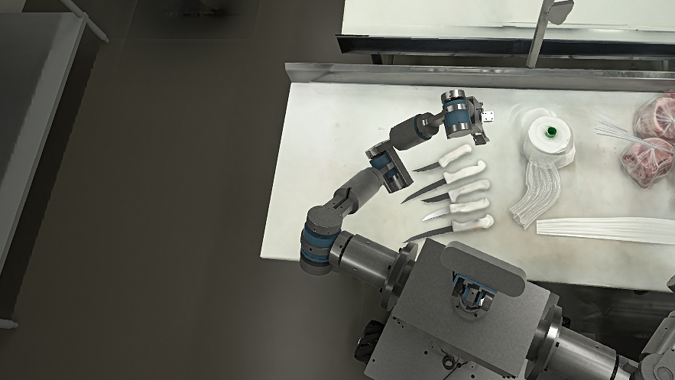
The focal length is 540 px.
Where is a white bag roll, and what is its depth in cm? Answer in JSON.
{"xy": [550, 136], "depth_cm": 163.8}
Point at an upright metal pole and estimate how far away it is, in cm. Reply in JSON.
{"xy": [556, 14], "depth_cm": 147.0}
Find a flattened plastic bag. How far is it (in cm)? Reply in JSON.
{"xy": [605, 228], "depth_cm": 161.0}
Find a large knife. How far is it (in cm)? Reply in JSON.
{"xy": [478, 169], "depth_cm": 173.4}
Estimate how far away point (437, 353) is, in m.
2.03
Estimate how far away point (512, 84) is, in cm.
182.6
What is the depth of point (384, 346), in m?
2.07
